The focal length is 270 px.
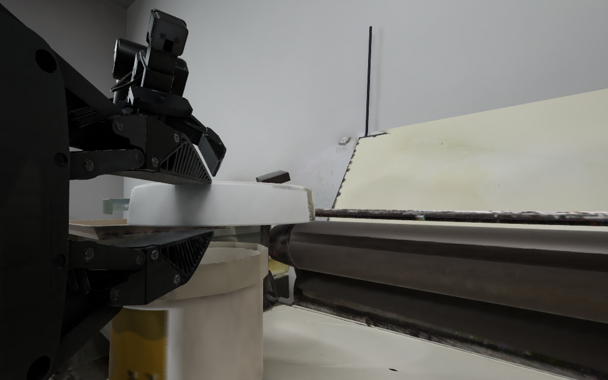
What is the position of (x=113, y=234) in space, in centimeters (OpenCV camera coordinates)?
(-47.3, 11.1, 68.4)

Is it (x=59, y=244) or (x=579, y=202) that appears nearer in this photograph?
(x=59, y=244)

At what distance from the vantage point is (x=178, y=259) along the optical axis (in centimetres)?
14.5

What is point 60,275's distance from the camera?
0.064 meters

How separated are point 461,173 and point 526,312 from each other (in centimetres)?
31.4

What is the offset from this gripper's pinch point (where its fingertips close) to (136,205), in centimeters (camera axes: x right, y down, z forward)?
(-4.9, 0.0, 1.4)

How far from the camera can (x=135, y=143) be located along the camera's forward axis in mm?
113

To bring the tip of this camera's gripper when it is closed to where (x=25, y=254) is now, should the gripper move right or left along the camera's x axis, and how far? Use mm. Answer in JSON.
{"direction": "right", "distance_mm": 18}

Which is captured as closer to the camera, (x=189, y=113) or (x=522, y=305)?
(x=522, y=305)

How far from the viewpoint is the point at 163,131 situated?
0.133m

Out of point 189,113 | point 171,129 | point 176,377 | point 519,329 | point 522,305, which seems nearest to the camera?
point 171,129

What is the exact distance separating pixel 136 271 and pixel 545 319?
1.394 ft

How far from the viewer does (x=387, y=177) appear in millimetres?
684

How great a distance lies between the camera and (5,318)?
5.3 cm

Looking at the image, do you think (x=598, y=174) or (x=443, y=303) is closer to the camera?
(x=443, y=303)

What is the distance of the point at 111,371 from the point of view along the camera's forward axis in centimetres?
23.8

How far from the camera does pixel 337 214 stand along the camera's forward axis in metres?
0.407

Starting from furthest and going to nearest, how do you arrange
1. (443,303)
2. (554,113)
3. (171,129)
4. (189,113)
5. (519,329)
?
(554,113) → (189,113) → (443,303) → (519,329) → (171,129)

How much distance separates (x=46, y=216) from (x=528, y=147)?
70.1 cm

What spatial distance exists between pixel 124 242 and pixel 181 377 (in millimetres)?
153

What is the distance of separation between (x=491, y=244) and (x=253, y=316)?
27.6 cm

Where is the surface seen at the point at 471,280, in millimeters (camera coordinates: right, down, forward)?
(195, 105, 320)

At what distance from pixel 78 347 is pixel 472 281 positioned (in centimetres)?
35.8

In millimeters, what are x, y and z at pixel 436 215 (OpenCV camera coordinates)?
(156, 30, 324)

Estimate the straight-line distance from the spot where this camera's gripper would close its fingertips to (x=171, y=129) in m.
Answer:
0.067

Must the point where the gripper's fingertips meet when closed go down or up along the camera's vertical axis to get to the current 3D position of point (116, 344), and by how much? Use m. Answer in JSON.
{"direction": "down", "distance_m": 0.121}

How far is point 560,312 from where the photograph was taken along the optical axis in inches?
11.24
